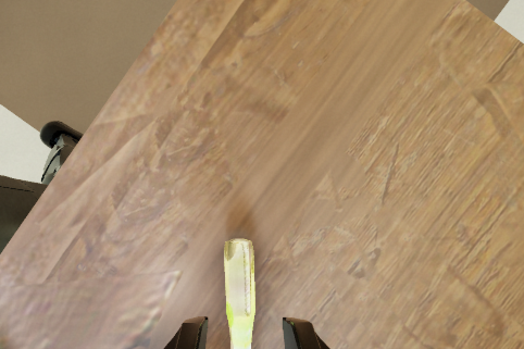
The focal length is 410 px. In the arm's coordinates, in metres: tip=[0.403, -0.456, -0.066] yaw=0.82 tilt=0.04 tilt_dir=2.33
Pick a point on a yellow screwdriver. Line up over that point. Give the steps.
Yellow screwdriver: pixel (239, 295)
Spot straight below the gripper: (242, 313)
Gap right in the image: about -0.001 m
Gap up in the image: about 0.009 m
Image right, in the arm's axes = (cos(yaw), sin(yaw)) = (cos(0.82), sin(0.82)) = (0.682, 0.731)
Image up, in the arm's axes = (-sin(yaw), cos(yaw)) = (-0.731, 0.682)
Move = gap right * image right + gap up * image up = -0.001 * (0.682, 0.731) + 0.009 * (-0.731, 0.682) = (-0.007, 0.005) m
Goal = tip + move = (0.403, -0.456) + (-0.007, 0.005) = (0.396, -0.451) m
Length of the move = sqrt((-0.007)^2 + 0.005^2) = 0.009 m
Lined up to begin with (within 0.02 m)? 0.009 < 0.02, so yes
